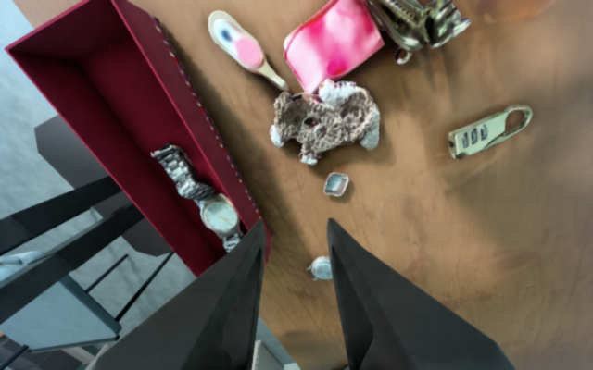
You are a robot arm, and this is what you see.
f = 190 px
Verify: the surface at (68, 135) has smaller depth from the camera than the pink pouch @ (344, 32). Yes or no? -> no
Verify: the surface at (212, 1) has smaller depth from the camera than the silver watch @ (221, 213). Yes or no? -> yes
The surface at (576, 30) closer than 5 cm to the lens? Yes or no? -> no
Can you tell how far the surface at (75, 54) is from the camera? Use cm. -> roughly 11 cm
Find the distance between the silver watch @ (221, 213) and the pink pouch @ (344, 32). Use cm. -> roughly 15 cm
